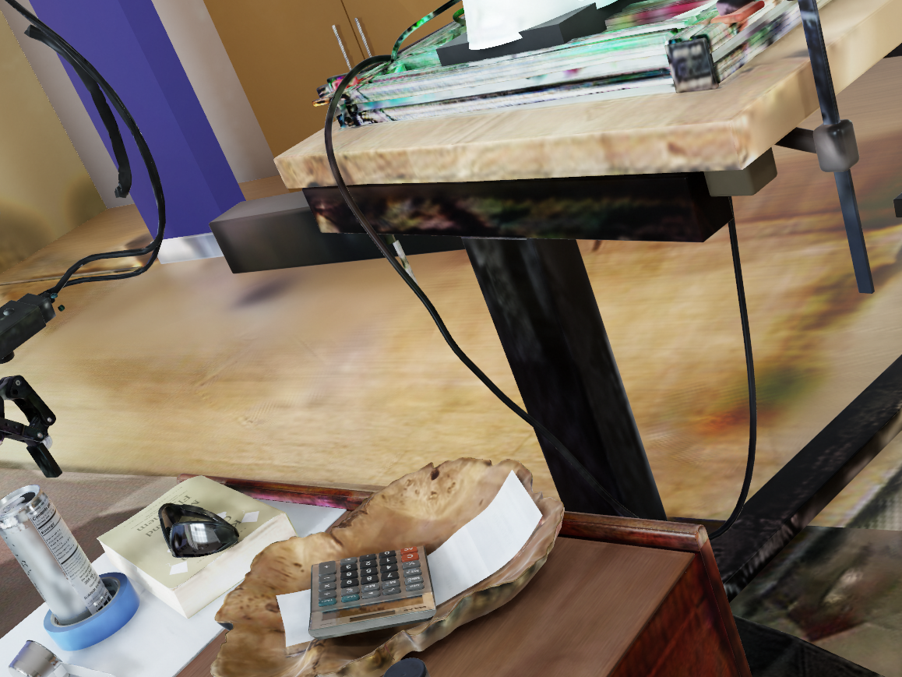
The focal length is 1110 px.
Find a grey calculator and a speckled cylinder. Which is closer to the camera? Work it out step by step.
Grey calculator: pixel (338, 612), depth ≈ 88.9 cm
Speckled cylinder: pixel (83, 587), depth ≈ 110.1 cm
Depths: 88.9 < 110.1
Closer: grey calculator
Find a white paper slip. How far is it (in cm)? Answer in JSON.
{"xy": [481, 545], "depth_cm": 94.5}
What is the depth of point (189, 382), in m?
2.987
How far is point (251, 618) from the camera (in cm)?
95.0
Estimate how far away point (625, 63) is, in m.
0.885
